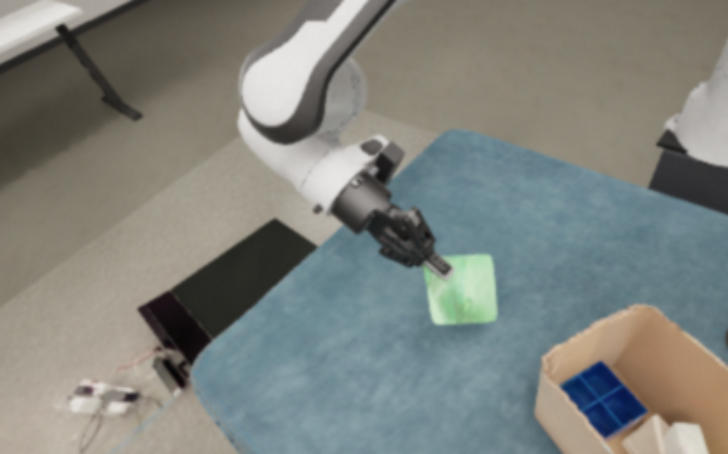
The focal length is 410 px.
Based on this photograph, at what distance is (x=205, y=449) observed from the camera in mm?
1334

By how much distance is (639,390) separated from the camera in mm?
473

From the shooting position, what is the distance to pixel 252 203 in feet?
6.881

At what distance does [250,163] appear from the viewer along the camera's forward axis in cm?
233.6

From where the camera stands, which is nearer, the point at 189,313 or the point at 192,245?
the point at 189,313

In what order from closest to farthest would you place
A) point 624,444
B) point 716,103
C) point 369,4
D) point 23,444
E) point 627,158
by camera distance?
point 369,4, point 624,444, point 716,103, point 23,444, point 627,158

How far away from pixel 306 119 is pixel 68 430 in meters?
1.688

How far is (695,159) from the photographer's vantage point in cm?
69.6

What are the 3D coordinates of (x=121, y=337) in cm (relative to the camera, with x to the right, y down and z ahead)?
(-100.0, 45.5, 171.8)

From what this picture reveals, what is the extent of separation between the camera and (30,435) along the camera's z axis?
1517 mm

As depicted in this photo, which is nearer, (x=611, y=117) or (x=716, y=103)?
(x=716, y=103)

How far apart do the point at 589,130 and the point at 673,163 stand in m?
1.312

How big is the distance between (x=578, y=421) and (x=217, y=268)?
170.0cm

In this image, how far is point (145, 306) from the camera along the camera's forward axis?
68.62 inches

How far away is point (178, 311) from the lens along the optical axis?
171.1 centimetres

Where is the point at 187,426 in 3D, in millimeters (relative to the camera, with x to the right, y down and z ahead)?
(-593, 672, 1398)

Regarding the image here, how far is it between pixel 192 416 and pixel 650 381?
4.625 ft
